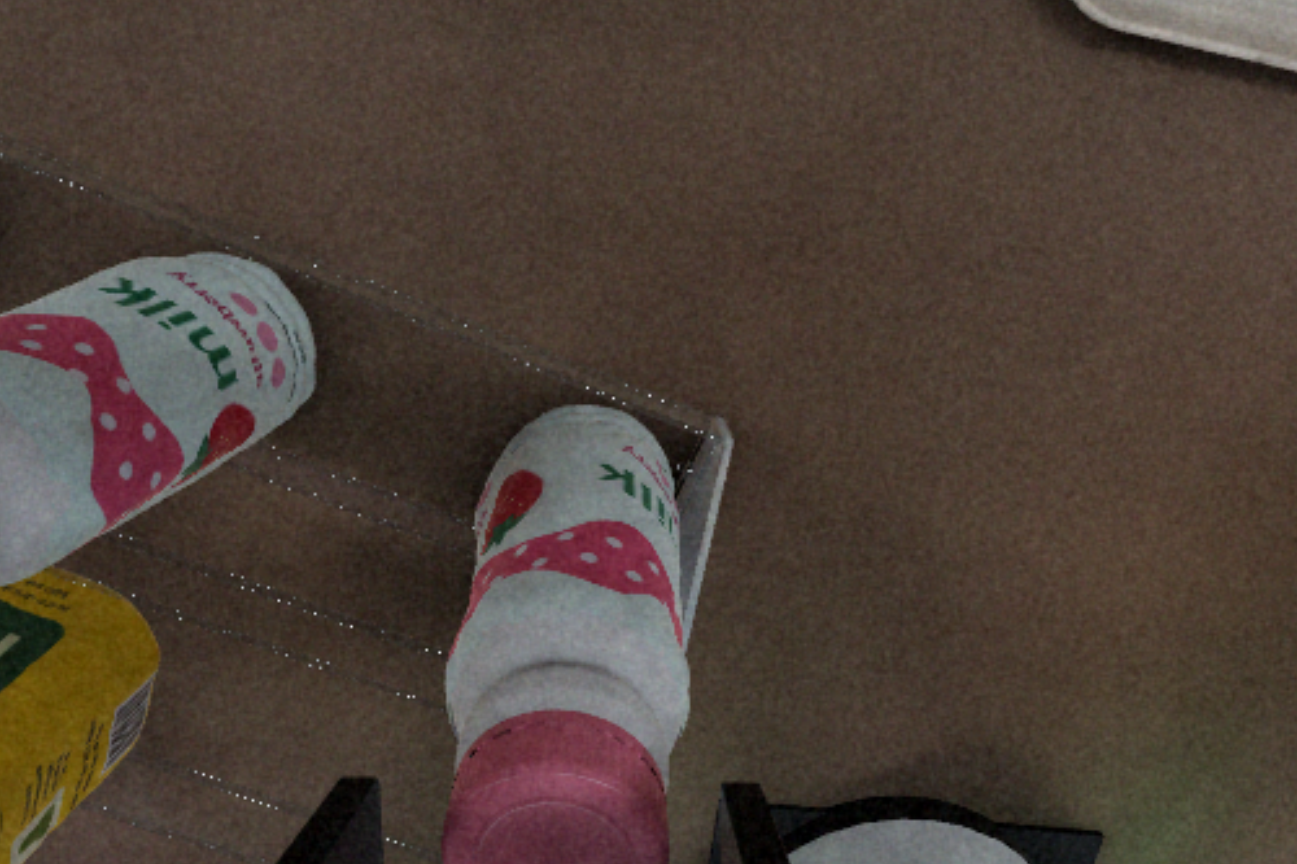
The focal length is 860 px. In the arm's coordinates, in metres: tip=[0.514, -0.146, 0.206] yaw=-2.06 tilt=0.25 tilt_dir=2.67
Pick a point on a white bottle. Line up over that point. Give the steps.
White bottle: pixel (551, 520)
Spot straight below the gripper: (582, 484)
Gap right in the picture ≈ -0.003 m
Gap up in the picture ≈ 0.030 m (measured parallel to the ground, though from here the point appears below the landing spot)
Picture right, in the arm's axes = (cos(yaw), sin(yaw)) = (cos(-2.06), sin(-2.06)) = (-0.470, -0.883)
Picture up, in the arm's axes = (-sin(yaw), cos(yaw)) = (0.883, -0.470)
Move = gap right × picture right + gap up × picture up = -0.003 × (-0.470, -0.883) + 0.030 × (0.883, -0.470) = (0.028, -0.011) m
Goal = tip + move = (0.514, -0.146) + (0.028, -0.011) = (0.542, -0.157) m
Distance to move = √(0.028² + (-0.011)²) = 0.030 m
Lined up before the move (within 0.02 m)? 0.030 ≥ 0.02, so no
